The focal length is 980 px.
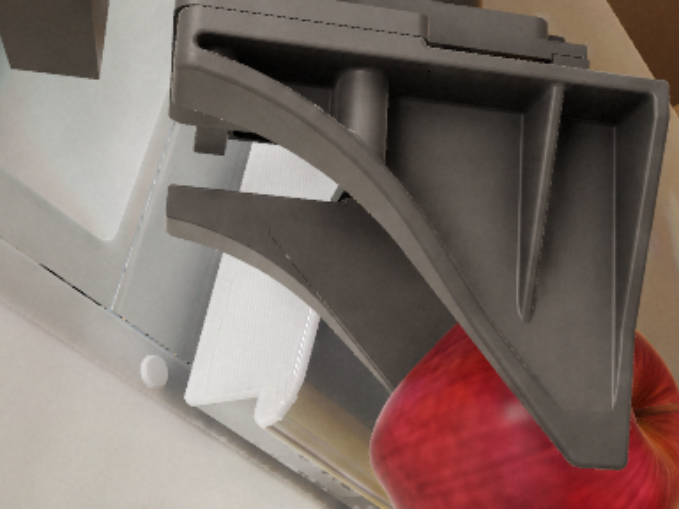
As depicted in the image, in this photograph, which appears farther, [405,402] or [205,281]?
[205,281]

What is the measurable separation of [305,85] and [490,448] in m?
0.086

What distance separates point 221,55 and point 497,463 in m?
0.102

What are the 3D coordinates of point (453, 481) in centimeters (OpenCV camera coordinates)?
(2.5, 4.9, 21.2)

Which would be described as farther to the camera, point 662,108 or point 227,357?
point 227,357

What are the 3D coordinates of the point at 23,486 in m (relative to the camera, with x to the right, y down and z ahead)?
(-0.144, 0.106, 0.449)

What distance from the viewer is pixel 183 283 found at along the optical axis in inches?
15.58

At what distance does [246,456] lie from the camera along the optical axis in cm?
39.9

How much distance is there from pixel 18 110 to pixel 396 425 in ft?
1.193

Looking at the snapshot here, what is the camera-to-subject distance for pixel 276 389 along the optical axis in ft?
1.103

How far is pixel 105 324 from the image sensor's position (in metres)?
0.357

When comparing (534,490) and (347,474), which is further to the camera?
(347,474)

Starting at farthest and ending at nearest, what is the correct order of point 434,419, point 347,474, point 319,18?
point 347,474
point 434,419
point 319,18

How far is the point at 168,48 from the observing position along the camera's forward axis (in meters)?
0.444

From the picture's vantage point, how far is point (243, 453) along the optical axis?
39.8cm

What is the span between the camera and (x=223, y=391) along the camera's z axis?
35.4 centimetres

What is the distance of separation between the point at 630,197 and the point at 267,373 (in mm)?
173

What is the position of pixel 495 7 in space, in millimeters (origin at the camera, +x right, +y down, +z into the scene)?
(89, -140, 552)

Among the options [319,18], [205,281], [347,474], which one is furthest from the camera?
[205,281]

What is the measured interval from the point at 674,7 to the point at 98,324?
1.537 m

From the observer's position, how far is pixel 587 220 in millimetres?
209

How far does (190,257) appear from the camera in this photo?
1.323ft

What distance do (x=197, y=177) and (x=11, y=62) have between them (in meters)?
0.145
